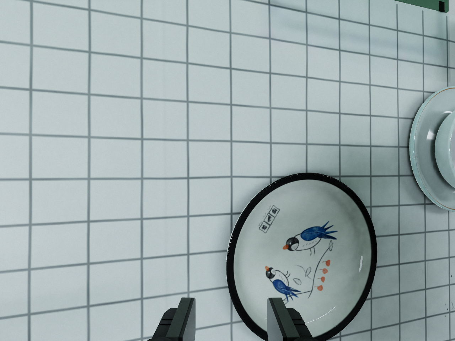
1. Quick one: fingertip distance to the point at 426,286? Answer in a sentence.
Measured at the fingertips, my distance to the point at 426,286 is 377 mm.
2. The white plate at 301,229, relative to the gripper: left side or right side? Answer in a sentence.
Compared with the jaws, the white plate at 301,229 is off to the right.
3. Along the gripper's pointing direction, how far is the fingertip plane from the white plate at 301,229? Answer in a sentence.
The forward offset of the white plate at 301,229 from the gripper's fingertips along the gripper's pointing direction is 177 mm.
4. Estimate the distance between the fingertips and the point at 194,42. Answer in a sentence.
The Euclidean distance from the gripper fingertips to the point at 194,42 is 259 mm.
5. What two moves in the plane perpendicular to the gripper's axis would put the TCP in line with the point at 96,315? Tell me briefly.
Move 123 mm to the left and 58 mm down.
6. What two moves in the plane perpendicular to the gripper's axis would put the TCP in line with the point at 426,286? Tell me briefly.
Shift 274 mm to the right and 84 mm down.
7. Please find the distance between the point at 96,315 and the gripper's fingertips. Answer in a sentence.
The gap between the jaw tips and the point at 96,315 is about 180 mm.
